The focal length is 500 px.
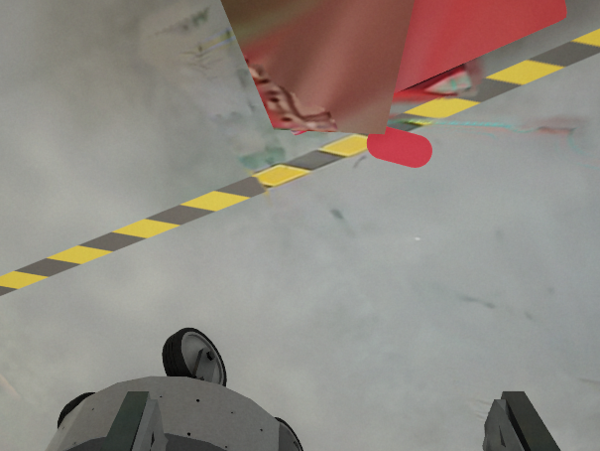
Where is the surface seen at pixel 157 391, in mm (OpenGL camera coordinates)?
(-264, -307, -924)

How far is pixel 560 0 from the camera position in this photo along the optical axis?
0.506m

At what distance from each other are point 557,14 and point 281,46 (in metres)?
0.284

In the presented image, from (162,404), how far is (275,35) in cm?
67.9

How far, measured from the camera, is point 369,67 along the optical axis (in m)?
0.520

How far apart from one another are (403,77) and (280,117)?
13.8 centimetres

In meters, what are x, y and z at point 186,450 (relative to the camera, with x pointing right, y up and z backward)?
(-0.192, -0.381, -0.849)

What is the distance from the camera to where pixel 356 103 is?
1.752 feet

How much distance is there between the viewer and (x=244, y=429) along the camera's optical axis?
908 mm

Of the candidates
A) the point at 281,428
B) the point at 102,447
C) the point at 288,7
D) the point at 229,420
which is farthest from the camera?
the point at 281,428

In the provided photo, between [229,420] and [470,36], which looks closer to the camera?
[470,36]

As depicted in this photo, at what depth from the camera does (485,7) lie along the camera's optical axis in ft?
1.666

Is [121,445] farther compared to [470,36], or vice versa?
[470,36]

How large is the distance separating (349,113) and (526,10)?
0.204m

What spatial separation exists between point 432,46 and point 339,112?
11.7 centimetres

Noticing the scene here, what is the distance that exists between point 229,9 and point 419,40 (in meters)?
0.197

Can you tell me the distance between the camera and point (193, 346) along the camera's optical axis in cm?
108.4

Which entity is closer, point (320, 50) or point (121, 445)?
point (121, 445)

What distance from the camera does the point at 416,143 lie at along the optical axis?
0.558 m

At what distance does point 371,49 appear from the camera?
1.685ft

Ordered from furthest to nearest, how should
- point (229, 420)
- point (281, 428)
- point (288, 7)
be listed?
1. point (281, 428)
2. point (229, 420)
3. point (288, 7)

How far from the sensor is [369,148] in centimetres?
57.2

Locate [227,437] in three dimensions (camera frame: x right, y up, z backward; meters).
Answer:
(-0.126, -0.368, -0.871)
